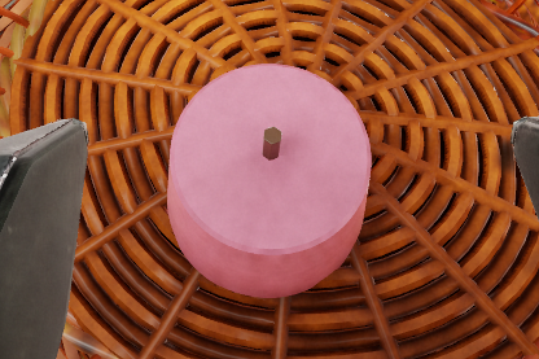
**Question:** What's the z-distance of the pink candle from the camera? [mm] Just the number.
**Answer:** 159

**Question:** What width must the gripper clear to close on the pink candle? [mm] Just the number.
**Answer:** 46

